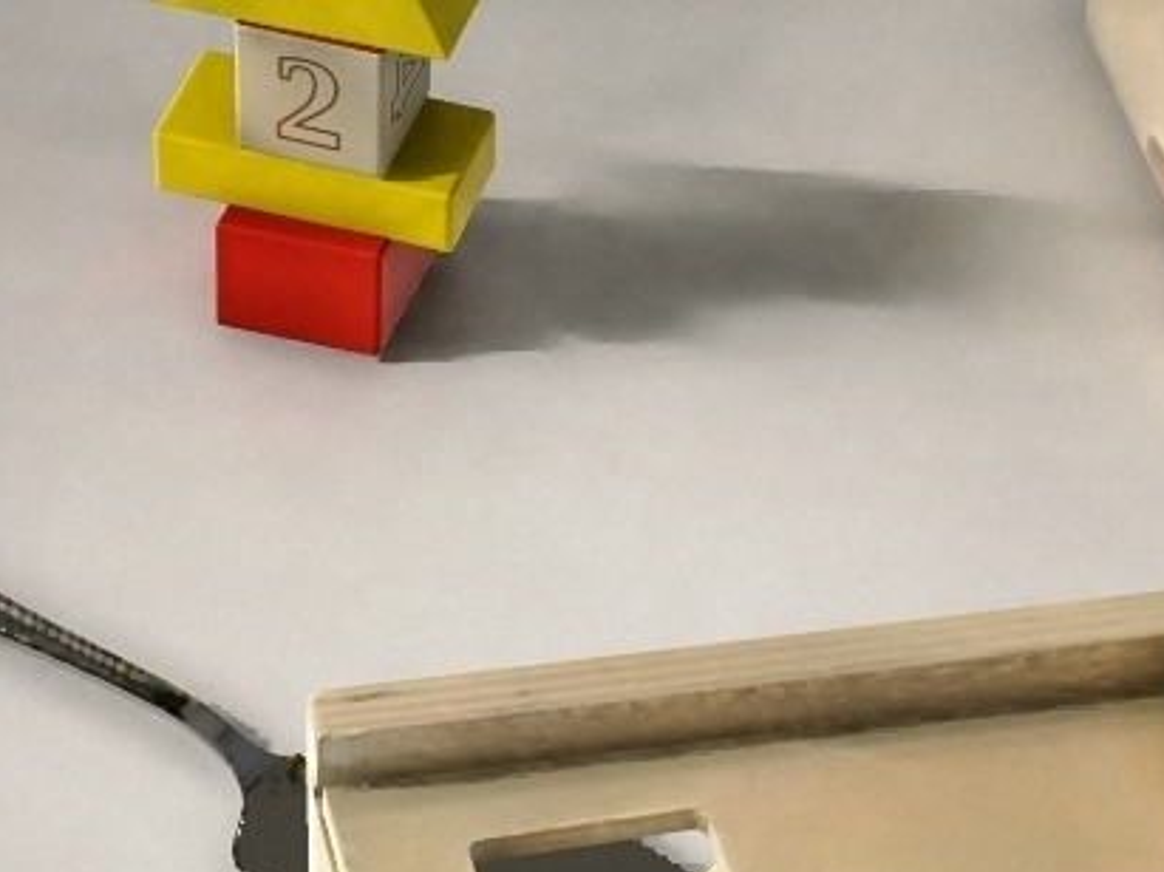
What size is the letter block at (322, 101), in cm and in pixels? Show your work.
Real size ≈ 3.5 cm
Endpoints: (235, 84), (413, 119)
Apparent size = √((413 - 235)² + (119 - 84)²) = 181 px
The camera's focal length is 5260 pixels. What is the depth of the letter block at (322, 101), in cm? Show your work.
Depth = focal length × real size / apparent size = 5260 × 3.5 / 181 = 101.7 cm
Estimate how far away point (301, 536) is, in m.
0.99
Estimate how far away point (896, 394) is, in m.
1.03
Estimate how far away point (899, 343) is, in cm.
104.1
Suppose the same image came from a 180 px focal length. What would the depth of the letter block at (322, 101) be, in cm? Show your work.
Depth = focal length × real size / apparent size = 180 × 3.5 / 181 = 3.5 cm
